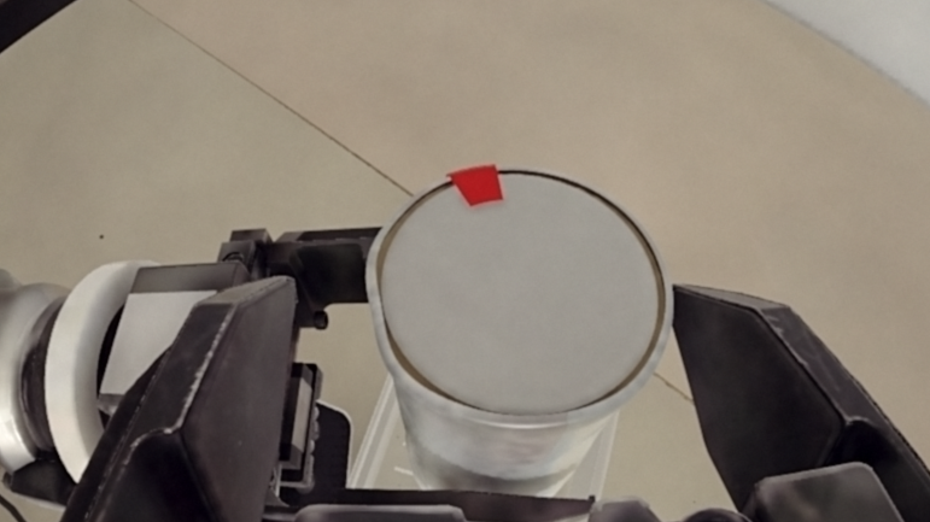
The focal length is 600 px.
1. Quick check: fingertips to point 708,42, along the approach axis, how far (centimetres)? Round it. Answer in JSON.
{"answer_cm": 38}
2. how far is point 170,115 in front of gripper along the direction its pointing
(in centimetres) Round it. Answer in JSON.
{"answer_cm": 31}
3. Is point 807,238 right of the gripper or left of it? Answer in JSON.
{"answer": "right"}
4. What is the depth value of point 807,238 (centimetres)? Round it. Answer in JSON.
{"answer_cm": 34}
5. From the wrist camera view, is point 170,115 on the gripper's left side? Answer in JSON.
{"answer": true}
